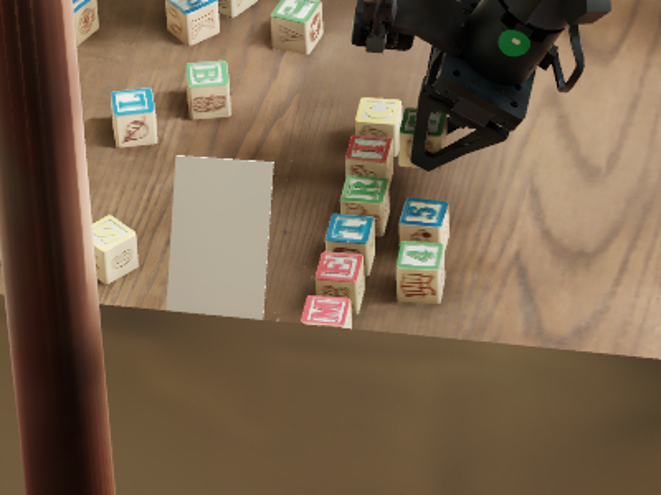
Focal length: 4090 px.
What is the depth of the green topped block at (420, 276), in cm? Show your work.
Actual size ≈ 4.2 cm
Edge pixels: (420, 242), (420, 303)
Apparent size = 303 − 242 = 61 px
Depth = focal length × actual size ÷ apparent size = 4090 × 4.2 ÷ 61 = 281.6 cm
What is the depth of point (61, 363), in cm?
183.5
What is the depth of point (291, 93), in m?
3.004
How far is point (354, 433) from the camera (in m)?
1.885
